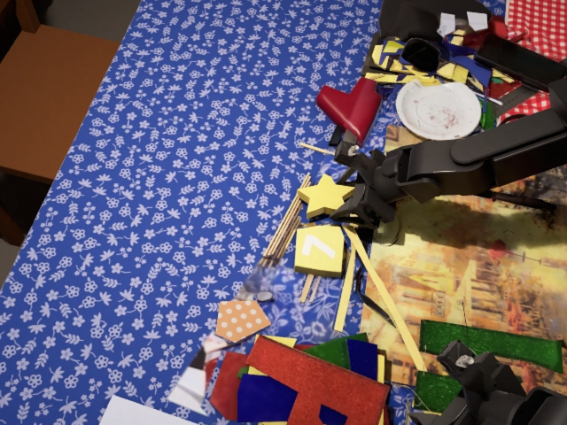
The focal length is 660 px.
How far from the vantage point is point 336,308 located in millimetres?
997

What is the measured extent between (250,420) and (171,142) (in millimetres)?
494

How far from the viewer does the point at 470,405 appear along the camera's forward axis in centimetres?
69.7

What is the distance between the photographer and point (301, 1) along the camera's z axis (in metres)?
1.33

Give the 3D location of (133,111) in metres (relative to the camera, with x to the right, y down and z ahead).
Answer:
(-0.266, -0.180, 1.170)

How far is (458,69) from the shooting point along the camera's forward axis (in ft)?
4.07

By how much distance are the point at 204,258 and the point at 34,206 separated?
3.498ft

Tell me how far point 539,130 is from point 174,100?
0.63m

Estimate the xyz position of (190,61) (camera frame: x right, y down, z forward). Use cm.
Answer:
(-17.3, -28.2, 123.4)

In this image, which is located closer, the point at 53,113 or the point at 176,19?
the point at 176,19

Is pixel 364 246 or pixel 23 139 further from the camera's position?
pixel 23 139

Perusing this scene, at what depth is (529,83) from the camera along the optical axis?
1.23 m

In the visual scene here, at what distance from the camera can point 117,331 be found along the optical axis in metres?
0.96

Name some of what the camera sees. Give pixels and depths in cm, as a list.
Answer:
- yellow star (321, 194): 106.2 cm
- red foam letter (314, 371): 92.0 cm
- white saucer (455, 102): 120.2 cm

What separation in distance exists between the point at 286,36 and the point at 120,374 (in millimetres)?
706

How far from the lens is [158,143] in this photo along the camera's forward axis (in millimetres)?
1136

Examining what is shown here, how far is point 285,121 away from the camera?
1.17 metres

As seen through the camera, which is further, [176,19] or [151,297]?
[176,19]
